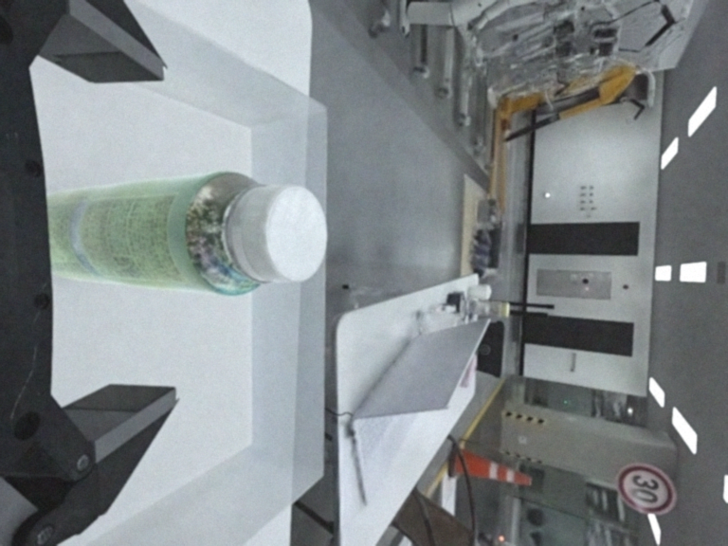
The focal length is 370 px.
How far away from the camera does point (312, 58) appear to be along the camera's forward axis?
1.674 m

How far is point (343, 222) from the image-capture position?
1961 mm

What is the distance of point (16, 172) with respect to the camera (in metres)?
0.064

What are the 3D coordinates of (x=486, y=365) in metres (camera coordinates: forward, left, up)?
(1.664, -0.553, -0.416)

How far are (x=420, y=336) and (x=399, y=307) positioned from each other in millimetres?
116

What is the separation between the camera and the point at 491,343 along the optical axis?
5.431 ft

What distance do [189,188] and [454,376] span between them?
2.181ft

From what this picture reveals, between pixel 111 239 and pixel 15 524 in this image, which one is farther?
pixel 111 239

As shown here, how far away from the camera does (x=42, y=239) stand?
0.069 metres

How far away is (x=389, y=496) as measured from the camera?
97.1 centimetres

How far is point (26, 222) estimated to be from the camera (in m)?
0.066

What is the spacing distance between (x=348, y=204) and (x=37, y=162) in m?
1.958

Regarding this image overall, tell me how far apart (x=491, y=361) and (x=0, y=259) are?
1759 mm

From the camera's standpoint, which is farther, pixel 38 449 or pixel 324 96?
pixel 324 96

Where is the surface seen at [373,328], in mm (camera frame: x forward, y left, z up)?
(853, -23, -128)

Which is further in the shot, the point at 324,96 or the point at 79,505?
the point at 324,96

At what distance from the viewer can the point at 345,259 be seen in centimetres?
199.4
